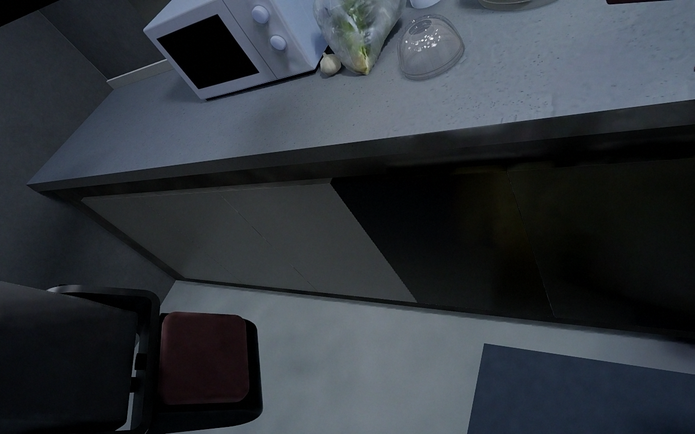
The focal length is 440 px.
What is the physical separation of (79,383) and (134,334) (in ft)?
0.055

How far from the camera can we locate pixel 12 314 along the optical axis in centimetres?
9.0

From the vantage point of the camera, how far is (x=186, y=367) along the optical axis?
0.333 ft

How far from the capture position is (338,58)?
1.054 metres

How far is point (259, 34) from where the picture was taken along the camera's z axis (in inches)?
41.77

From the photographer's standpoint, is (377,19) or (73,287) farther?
(377,19)

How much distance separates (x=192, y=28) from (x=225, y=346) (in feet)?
3.902

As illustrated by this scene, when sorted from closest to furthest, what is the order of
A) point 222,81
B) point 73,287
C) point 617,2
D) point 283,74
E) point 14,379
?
1. point 14,379
2. point 73,287
3. point 617,2
4. point 283,74
5. point 222,81

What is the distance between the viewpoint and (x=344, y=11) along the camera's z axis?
94.7cm

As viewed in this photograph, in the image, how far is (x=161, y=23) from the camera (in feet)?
3.768

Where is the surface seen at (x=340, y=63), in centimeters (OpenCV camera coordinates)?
(-1.6, -37.1, 106.2)

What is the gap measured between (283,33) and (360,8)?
0.676 feet

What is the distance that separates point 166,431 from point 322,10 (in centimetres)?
99.3

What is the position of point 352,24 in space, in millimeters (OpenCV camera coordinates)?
(10, -422, 964)

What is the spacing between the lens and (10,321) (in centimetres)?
8.9

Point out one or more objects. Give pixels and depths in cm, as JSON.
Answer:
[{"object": "clear glass bowl", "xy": [427, 50], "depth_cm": 82.7}]

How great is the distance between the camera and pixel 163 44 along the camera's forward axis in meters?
1.208

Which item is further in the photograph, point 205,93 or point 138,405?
point 205,93
